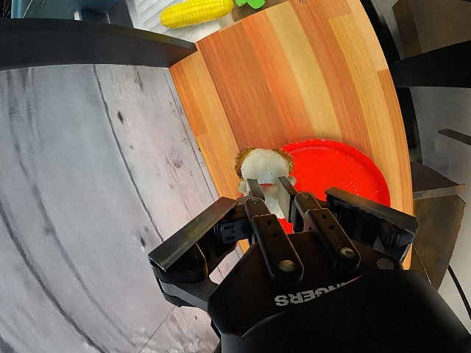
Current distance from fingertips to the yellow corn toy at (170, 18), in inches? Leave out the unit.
8.5
